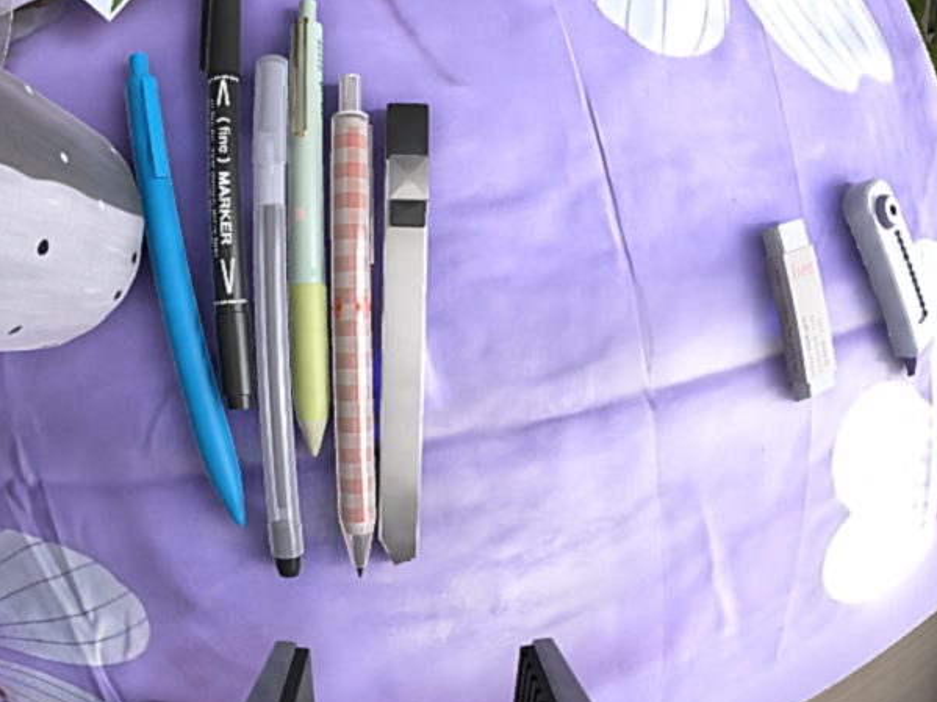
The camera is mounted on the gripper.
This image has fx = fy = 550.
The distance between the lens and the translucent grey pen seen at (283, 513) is 13.7 cm.
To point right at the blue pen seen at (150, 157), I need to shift 7.4 cm to the left and 12.4 cm up.
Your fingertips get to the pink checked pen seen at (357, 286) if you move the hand 1.4 cm to the left, 8.7 cm up and 4.0 cm forward.
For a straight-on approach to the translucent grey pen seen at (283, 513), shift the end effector 3.4 cm to the left and 2.6 cm up.
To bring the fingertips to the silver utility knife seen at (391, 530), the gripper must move 0.5 cm to the left, 2.0 cm up and 4.2 cm forward.
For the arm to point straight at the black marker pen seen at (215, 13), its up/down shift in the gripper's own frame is 17.0 cm up.
